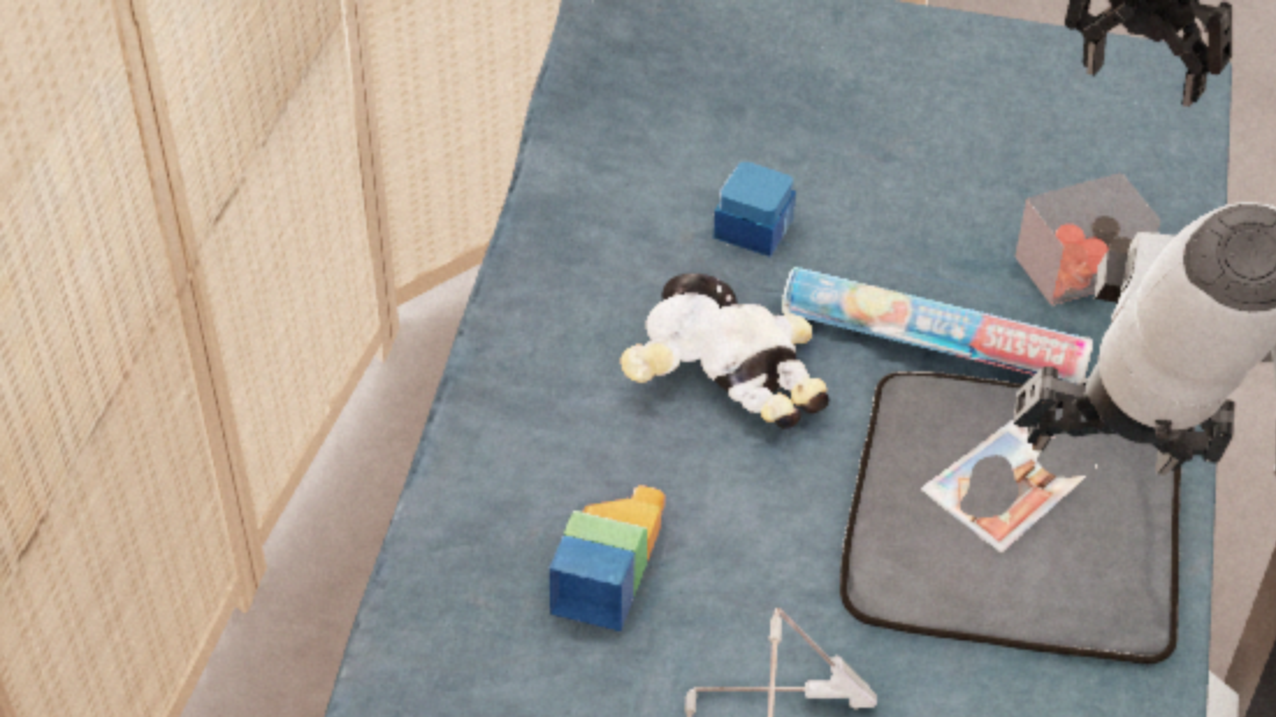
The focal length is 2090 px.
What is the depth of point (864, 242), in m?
2.086
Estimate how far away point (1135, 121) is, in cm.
223.6
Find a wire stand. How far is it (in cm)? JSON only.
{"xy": [836, 685], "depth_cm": 167.8}
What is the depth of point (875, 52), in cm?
229.5
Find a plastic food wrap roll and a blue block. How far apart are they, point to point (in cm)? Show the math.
Plastic food wrap roll: at (894, 309), depth ≈ 196.3 cm
Blue block: at (766, 219), depth ≈ 203.4 cm
Difference in the image plane ≈ 15.1 cm
Depth difference = 203.4 - 196.3 = 7.1 cm
Distance = √(difference in the image plane² + depth difference²) = √(15.1² + 7.1²) = 16.7 cm
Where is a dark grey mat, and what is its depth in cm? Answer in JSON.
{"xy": [929, 576], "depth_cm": 179.5}
